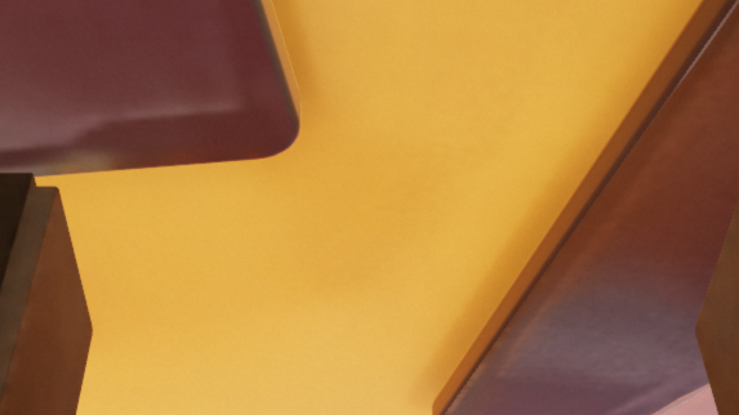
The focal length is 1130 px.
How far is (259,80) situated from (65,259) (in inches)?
2.05

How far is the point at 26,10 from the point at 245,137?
0.136 feet

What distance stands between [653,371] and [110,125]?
0.135 meters

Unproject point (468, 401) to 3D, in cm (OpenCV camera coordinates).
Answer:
(2.3, 4.6, 26.5)

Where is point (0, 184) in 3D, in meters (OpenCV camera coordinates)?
(-0.042, -0.003, 0.128)

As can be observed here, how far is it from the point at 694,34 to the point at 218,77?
0.072m

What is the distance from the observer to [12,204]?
126 millimetres

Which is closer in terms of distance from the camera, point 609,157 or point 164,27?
point 164,27

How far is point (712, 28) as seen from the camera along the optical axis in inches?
6.47

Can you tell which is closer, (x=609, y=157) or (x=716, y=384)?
(x=716, y=384)

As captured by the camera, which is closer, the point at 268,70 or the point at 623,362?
the point at 268,70

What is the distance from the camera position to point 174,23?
6.46 inches

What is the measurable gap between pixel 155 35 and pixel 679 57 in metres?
0.079

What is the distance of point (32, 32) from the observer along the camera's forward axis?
0.544 ft

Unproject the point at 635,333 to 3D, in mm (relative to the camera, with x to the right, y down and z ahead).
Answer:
(56, 26, 237)

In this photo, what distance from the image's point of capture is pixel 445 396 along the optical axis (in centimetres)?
27.1

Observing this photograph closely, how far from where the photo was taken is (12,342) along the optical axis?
0.113 metres

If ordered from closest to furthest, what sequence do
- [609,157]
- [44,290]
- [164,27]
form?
[44,290] < [164,27] < [609,157]

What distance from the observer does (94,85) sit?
6.92 inches

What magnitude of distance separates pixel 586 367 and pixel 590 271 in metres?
0.041

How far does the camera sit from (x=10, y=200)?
127 mm

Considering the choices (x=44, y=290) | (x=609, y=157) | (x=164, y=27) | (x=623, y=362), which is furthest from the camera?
(x=623, y=362)

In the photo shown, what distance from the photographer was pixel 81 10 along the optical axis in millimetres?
162
